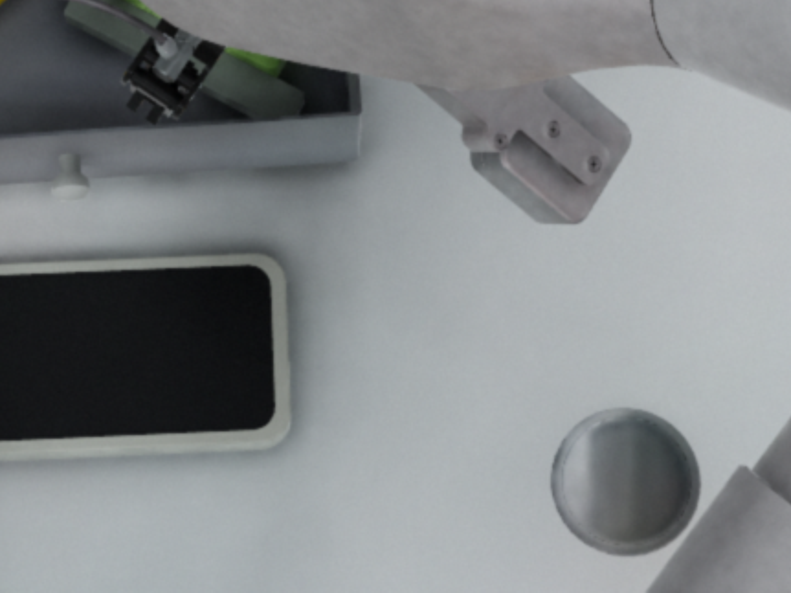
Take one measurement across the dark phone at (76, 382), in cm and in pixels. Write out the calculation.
Actual size ~ 7.7 cm
Edges: (72, 260), (80, 456)
Apparent size = sqrt((80 - 72)**2 + (456 - 260)**2) = 196 px
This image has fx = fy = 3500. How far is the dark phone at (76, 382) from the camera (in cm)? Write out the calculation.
Distance = focal length * actual size / apparent size = 3500 * 7.7 / 196 = 137.5 cm
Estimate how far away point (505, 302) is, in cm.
139.3
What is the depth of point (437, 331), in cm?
138.7
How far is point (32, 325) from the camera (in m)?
1.363
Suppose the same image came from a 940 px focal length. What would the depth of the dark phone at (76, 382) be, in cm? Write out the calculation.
Distance = focal length * actual size / apparent size = 940 * 7.7 / 196 = 36.9 cm
